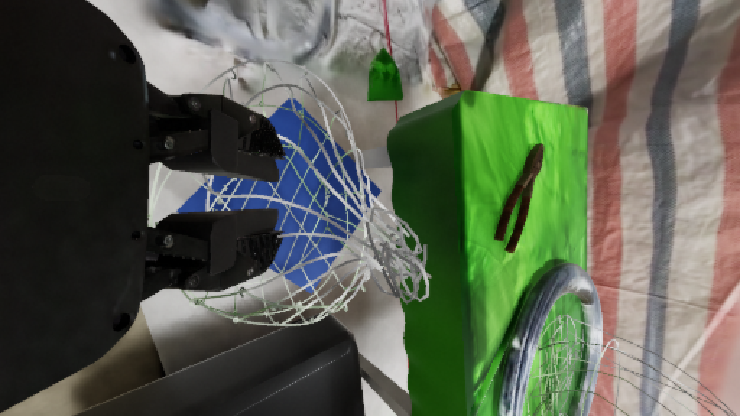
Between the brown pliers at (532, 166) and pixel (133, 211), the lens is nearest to pixel (133, 211).
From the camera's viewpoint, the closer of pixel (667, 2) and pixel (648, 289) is pixel (667, 2).
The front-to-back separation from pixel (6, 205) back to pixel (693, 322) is 25.0 in.
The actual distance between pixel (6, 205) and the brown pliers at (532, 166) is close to 18.6 in.
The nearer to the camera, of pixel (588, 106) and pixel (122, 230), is pixel (122, 230).
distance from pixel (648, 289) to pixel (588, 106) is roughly 23.4 in
